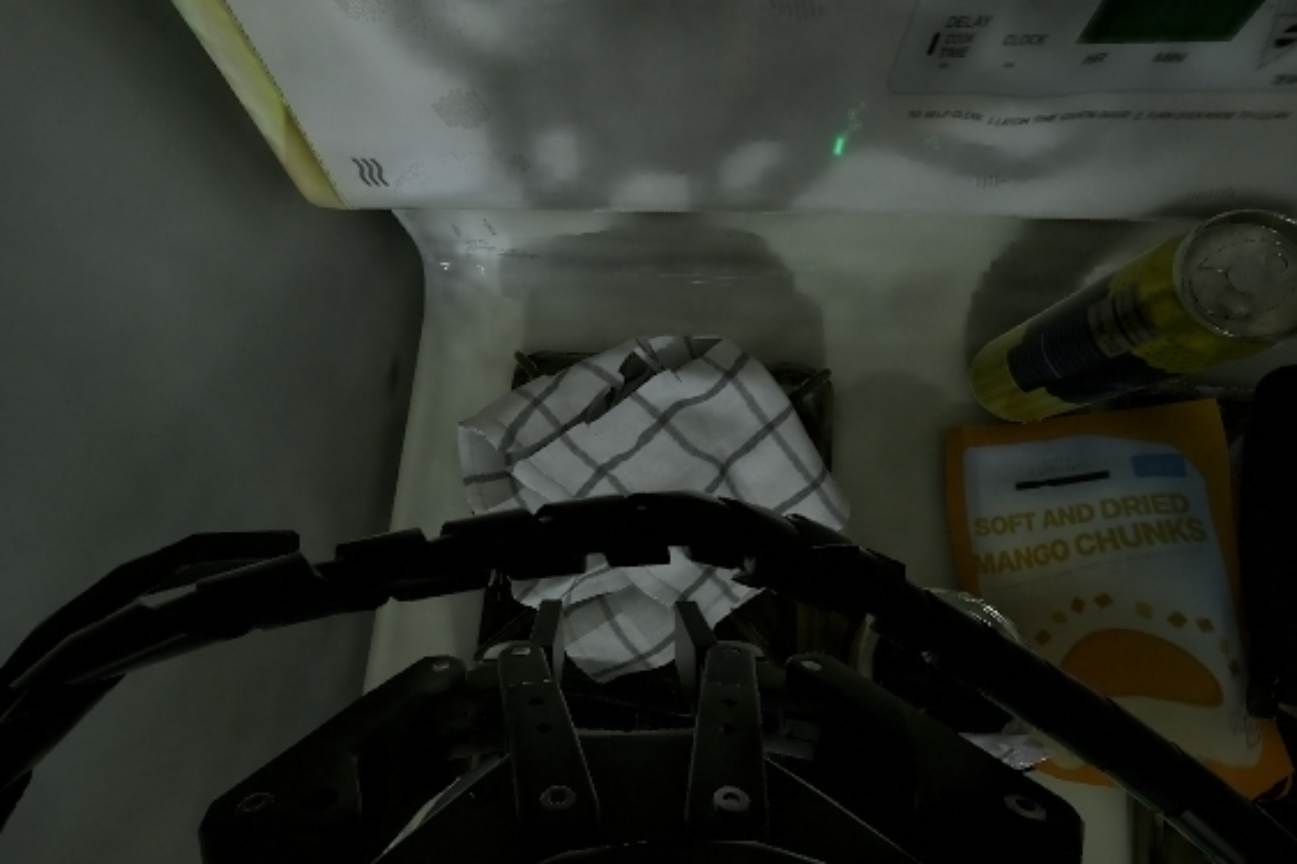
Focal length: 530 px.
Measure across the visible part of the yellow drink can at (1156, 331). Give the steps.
Actual span ≈ 5.6 cm
Edges: (1132, 260), (1172, 379)
Span in the image = √((1172 - 1132)² + (379 - 260)²) = 126 px
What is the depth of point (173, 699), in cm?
24.6
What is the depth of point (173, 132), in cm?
22.5
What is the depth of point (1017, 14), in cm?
16.8
